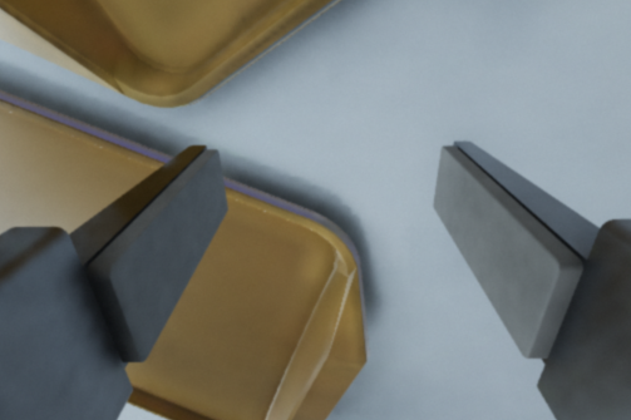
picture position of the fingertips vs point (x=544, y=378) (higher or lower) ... higher
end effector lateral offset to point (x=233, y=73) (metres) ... left 0.038
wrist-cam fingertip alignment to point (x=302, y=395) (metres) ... left 0.016, down 0.174
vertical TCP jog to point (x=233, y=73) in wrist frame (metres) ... up 0.019
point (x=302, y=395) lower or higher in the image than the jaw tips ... lower
